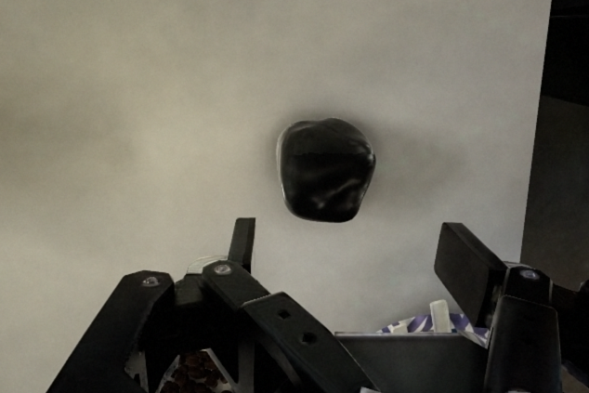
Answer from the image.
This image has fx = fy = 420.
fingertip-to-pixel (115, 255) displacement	13.5 cm to the left, 6.3 cm down and 10.6 cm forward
